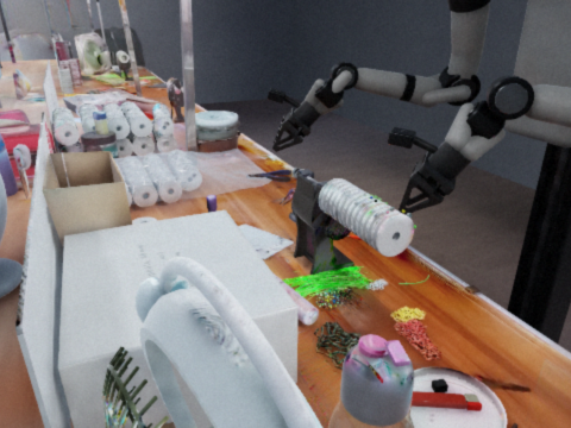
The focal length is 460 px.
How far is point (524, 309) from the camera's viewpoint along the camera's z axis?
1178 mm

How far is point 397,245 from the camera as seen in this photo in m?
0.586

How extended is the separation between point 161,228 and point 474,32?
2.602 feet

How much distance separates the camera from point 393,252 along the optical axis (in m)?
0.587

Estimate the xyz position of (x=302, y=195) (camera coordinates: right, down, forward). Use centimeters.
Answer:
(2.9, -3.1, 76.8)

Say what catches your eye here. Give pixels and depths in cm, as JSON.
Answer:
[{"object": "brown cardboard box", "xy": [91, 183], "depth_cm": 85.5}, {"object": "black hand winder", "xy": [309, 215], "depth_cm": 74.7}, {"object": "red lighter", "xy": [456, 398], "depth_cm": 52.0}, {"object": "white desk fan", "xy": [194, 377], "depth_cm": 24.6}]

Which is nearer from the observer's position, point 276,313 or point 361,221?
point 276,313

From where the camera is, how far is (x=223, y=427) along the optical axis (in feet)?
0.752

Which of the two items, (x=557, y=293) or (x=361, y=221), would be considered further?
(x=557, y=293)

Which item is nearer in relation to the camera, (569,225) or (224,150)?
(569,225)

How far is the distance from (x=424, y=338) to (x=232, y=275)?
0.278m

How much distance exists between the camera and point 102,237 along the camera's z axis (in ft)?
2.200

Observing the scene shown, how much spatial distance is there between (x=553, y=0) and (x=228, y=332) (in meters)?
0.928

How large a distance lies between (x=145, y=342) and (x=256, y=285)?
0.224 metres

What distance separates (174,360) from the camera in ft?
0.853

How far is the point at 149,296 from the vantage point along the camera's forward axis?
0.347 m

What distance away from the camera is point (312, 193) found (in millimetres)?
736

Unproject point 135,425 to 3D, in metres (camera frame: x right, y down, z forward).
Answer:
(-0.081, 0.113, 0.246)
